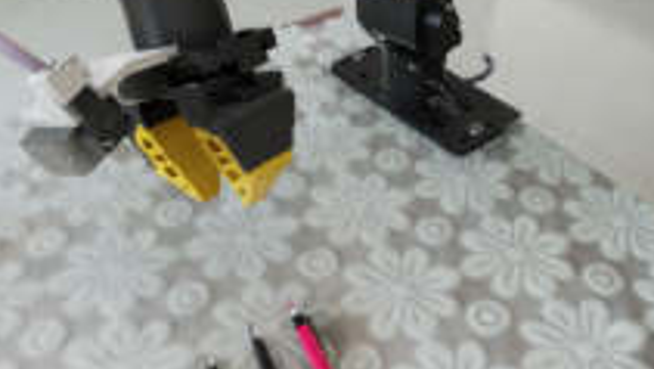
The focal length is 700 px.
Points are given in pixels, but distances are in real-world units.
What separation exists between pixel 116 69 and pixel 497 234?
349mm

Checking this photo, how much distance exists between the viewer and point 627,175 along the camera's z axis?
69.07 inches

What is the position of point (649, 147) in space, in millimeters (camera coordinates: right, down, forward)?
(873, -102, 1833)

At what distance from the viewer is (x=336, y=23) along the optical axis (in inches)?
33.33

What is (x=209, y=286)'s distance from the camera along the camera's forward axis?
0.549m

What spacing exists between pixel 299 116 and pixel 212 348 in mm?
278

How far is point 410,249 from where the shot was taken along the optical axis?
56.8 cm

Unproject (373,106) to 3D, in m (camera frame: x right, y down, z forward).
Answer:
(0.050, -0.081, 0.716)

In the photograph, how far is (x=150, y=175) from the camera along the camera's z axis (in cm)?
64.8

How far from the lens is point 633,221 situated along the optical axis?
0.580 meters

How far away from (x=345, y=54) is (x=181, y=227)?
306mm

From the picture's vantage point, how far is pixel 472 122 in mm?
670

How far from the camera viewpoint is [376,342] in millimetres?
505

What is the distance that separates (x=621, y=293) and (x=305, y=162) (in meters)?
0.293
